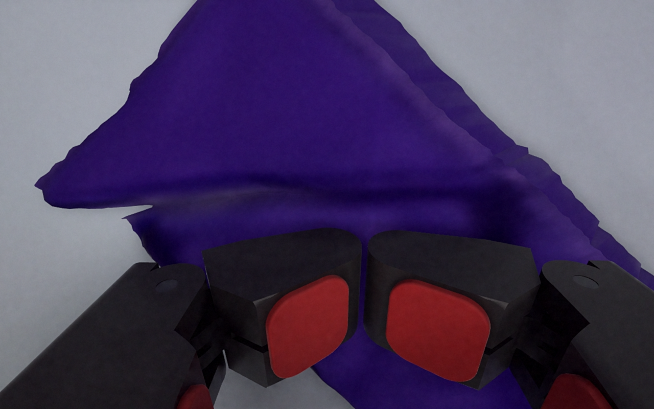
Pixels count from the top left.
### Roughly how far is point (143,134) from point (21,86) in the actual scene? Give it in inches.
Somewhere around 2.8 in.

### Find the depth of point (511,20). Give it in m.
I'd say 0.148 m.

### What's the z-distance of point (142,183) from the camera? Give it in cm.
I'd estimate 13.6 cm.

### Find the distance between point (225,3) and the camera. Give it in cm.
13.3 cm from the camera.

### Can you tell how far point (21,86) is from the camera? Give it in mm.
147 mm, roughly.

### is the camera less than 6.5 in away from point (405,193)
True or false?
true

